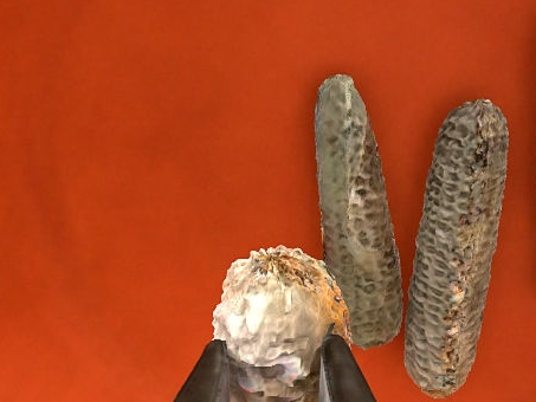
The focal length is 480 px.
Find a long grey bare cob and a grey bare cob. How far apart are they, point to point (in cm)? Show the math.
Long grey bare cob: pixel (451, 306), depth ~ 18.0 cm
Grey bare cob: pixel (340, 127), depth ~ 16.3 cm
Difference in the image plane ~ 7.8 cm
Depth difference = 18.0 - 16.3 = 1.7 cm
Total distance = sqrt(difference in the image plane**2 + depth difference**2) = sqrt(7.8**2 + 1.7**2) = 8.0 cm
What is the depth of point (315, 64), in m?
0.174
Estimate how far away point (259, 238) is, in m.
0.206
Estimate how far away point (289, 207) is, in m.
0.199
